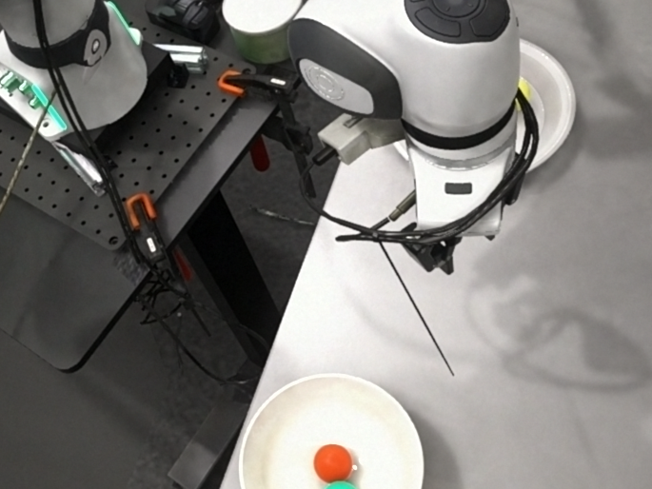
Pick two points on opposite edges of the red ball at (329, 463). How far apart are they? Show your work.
Physical span ≈ 3.9 cm
Opposite edges: (313, 467), (352, 458)
Span in pixels = √((352 - 313)² + (467 - 458)²) = 40 px
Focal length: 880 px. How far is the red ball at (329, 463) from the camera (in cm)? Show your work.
Distance from the camera = focal length × physical span / span in pixels = 880 × 3.9 / 40 = 85.8 cm
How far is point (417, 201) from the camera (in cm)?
69.3
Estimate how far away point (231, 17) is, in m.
1.123
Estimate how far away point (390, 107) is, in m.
0.661
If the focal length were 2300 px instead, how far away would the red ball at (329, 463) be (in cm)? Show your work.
Distance from the camera = focal length × physical span / span in pixels = 2300 × 3.9 / 40 = 224.2 cm
